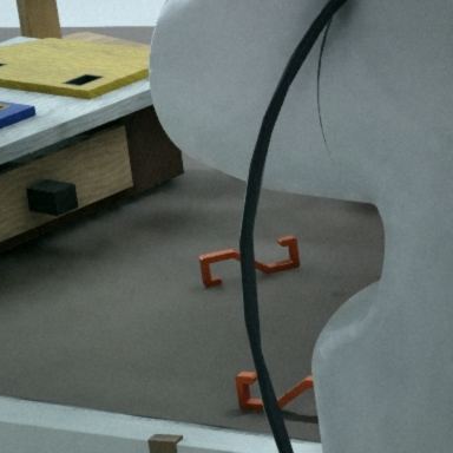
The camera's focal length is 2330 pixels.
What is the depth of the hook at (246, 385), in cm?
128.2
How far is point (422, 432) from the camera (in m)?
0.983
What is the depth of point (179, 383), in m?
1.355
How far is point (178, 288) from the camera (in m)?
1.517
